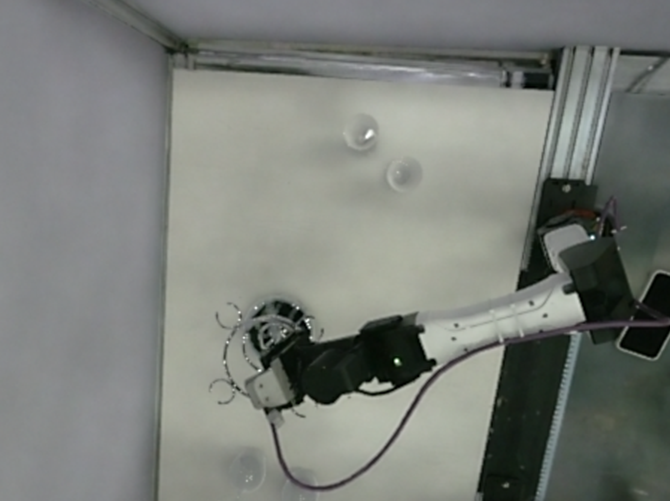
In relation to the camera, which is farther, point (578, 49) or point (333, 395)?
point (578, 49)

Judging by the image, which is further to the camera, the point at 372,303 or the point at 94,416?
the point at 372,303

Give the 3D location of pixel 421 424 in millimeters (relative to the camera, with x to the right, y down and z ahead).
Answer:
(176, 369, 1138)

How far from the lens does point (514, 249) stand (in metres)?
1.086

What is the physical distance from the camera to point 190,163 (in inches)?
43.02

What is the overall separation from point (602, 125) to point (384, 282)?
469 millimetres

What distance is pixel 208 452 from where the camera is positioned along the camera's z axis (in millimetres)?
1172

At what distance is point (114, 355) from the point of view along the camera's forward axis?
3.174ft

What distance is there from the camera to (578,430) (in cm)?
112.4

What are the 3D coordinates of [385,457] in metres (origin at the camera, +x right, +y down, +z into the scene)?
(0.104, 0.448, 1.152)

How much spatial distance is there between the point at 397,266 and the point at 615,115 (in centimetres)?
45.4

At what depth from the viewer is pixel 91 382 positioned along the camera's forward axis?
883 mm

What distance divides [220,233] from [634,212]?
0.778 m

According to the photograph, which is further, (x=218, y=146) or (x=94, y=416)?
(x=218, y=146)

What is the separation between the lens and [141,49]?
3.217ft

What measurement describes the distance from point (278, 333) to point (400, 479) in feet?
1.396

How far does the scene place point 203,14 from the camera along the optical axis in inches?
36.53

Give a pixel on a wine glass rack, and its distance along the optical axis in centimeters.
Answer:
(264, 333), 110.8 centimeters
